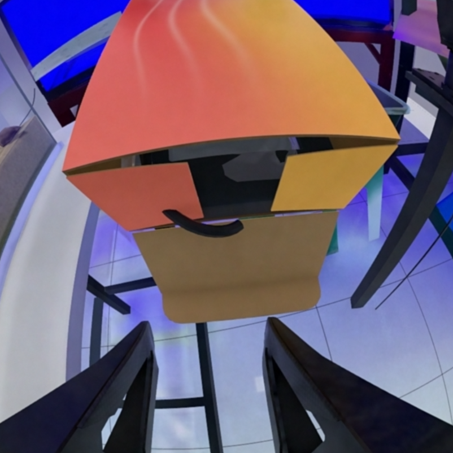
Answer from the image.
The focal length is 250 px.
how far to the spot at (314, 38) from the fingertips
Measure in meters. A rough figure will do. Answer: About 0.11 metres
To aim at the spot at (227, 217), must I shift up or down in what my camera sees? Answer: Up
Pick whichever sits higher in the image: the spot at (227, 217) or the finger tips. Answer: The spot at (227, 217)
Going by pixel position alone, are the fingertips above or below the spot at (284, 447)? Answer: Above
